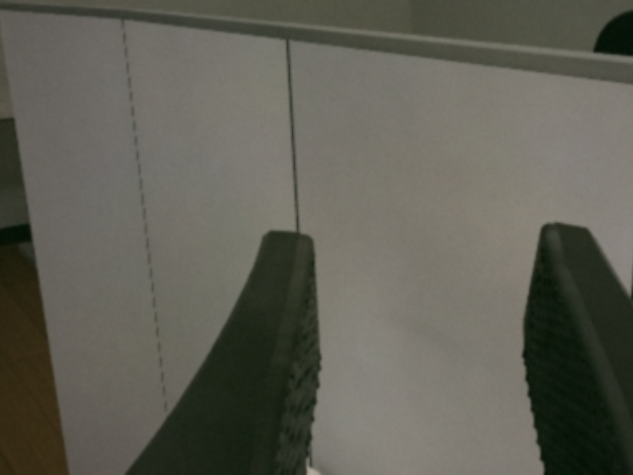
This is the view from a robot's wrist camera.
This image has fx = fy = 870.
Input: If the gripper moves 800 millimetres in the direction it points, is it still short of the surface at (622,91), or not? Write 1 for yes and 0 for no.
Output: 0
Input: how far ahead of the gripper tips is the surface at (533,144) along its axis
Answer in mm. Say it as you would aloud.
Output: three hundred fifty-two millimetres
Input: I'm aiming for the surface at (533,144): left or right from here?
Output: right
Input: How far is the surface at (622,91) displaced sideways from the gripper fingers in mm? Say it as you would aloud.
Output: one hundred twenty-three millimetres right
